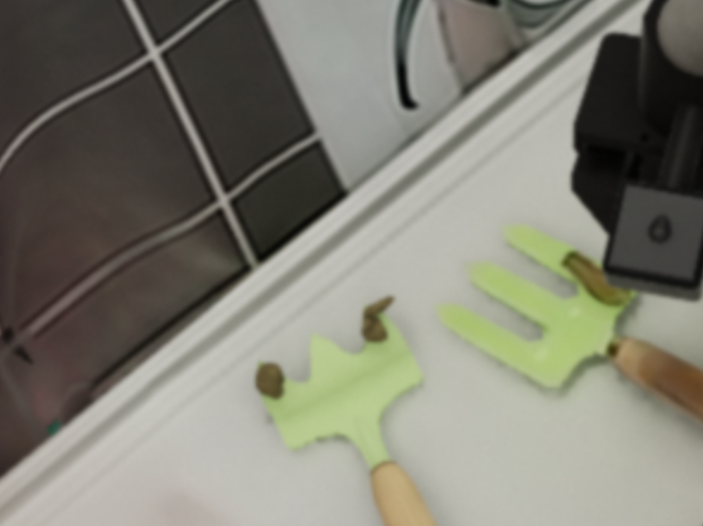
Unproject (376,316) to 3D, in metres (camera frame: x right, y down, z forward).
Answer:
(0.012, 0.025, 2.793)

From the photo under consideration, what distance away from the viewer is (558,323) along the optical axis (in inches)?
109.64

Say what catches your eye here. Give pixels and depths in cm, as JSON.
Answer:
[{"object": "green hand rake", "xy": [338, 383], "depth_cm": 280.7}]

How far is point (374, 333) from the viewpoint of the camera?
2793 mm

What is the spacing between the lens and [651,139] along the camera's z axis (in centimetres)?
256.8

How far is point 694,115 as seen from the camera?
8.345 ft

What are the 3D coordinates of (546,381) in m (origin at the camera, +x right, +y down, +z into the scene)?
(0.089, 0.054, 2.769)

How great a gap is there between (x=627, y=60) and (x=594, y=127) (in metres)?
0.044

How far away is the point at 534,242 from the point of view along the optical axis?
9.237ft

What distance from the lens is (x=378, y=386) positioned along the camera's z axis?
2802mm

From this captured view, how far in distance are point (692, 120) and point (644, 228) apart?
56mm

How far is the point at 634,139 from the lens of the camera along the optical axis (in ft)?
8.426

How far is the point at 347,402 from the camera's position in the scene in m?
2.803
